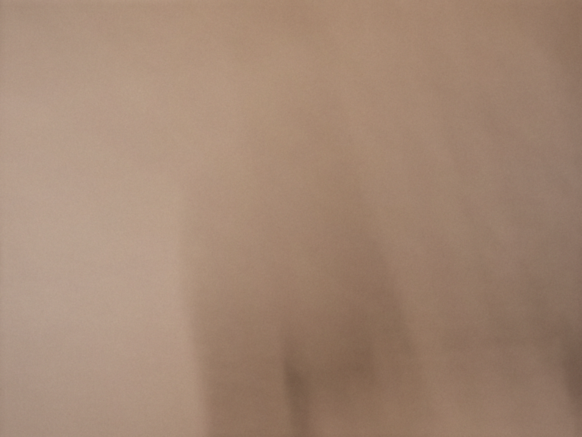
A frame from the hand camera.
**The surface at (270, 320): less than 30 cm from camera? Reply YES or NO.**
YES

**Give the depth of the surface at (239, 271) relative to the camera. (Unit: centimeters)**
roughly 15.6 cm

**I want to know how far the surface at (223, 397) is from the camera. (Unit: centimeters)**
roughly 15.1 cm

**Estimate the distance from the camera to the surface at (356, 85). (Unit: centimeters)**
roughly 16.5 cm

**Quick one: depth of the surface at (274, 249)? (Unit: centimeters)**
roughly 15.7 cm

